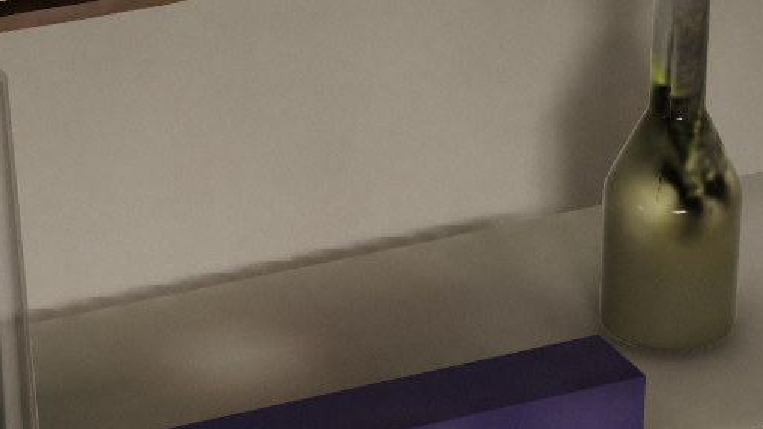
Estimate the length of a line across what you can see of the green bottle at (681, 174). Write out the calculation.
True span: about 6.0 cm
Endpoints: (608, 172), (740, 177)
Apparent span = sqrt((740 - 608)^2 + (177 - 172)^2) = 132 px
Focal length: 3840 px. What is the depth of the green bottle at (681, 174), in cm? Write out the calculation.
Depth = focal length * true span / apparent span = 3840 * 6.0 / 132 = 174.5 cm
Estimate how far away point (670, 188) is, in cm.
173.6
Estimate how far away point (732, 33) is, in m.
1.900
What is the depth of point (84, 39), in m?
1.753
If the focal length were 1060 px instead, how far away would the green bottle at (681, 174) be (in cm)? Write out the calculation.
Depth = focal length * true span / apparent span = 1060 * 6.0 / 132 = 48.2 cm
